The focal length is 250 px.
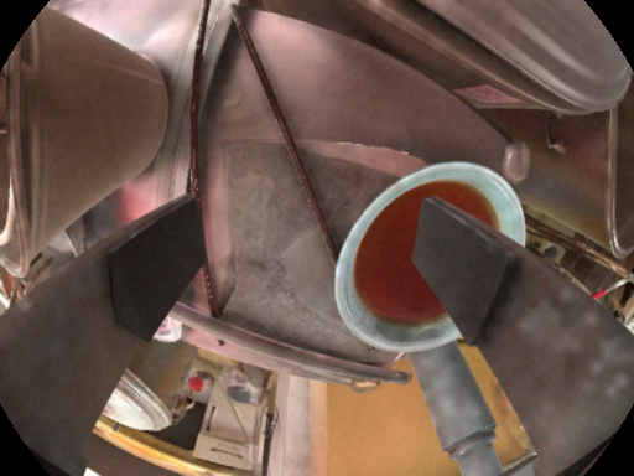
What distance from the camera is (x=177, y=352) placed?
40.8cm

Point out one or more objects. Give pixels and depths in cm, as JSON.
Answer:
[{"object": "long chopstick", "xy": [253, 51], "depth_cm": 13.4}, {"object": "long dark brown chopsticks", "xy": [199, 34], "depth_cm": 11.9}]

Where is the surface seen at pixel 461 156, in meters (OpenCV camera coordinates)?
(0.131, -0.074, 0.189)

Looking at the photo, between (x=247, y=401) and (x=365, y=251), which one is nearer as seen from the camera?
(x=365, y=251)

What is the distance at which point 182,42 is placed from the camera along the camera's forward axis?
138mm

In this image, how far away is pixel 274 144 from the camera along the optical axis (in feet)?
0.598

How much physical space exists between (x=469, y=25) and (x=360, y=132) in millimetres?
117

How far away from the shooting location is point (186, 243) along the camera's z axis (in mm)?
80

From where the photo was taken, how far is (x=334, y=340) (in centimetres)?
27.2

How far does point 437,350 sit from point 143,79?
833 millimetres

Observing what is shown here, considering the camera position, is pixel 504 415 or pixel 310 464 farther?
pixel 504 415

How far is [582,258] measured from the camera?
0.485 metres

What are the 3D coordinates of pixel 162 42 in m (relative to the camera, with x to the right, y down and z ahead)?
(-0.133, -0.169, 0.135)

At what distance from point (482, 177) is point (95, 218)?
37.3 centimetres

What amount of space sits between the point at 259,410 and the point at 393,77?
68.88 inches

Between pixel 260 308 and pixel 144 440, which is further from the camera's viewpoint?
pixel 144 440

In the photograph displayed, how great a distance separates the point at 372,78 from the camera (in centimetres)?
16.3

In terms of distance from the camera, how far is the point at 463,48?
0.351 ft
